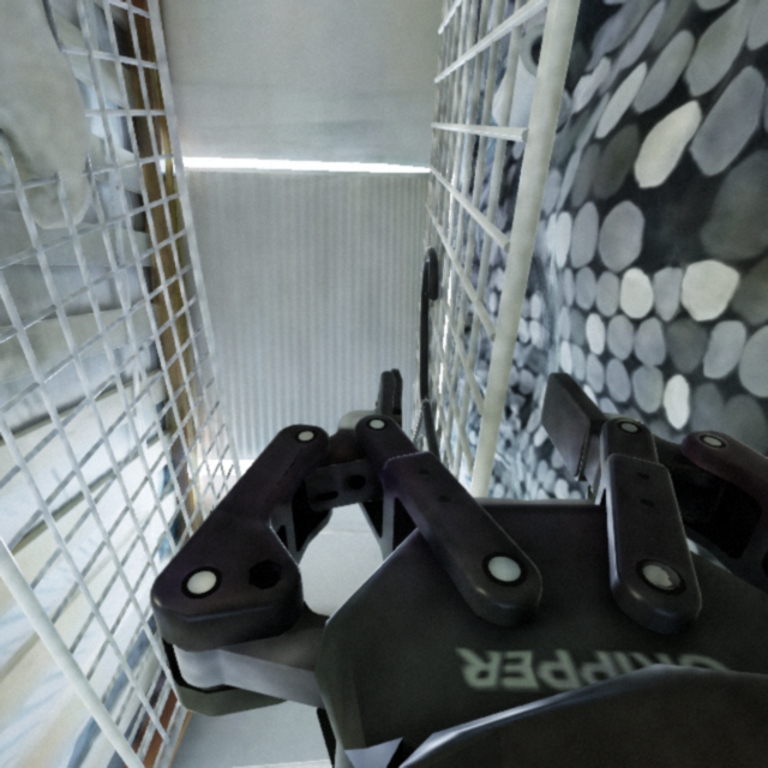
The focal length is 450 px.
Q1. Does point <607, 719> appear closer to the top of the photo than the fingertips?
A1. No

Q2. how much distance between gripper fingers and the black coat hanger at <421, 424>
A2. 0.135 m

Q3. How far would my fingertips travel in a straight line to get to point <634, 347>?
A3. 0.185 m

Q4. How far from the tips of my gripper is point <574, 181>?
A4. 0.285 m

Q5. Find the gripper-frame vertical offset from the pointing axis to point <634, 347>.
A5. Down: 0.029 m

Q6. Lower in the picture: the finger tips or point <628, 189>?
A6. The finger tips

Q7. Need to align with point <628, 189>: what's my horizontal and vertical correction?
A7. Right: 0.121 m, then up: 0.066 m

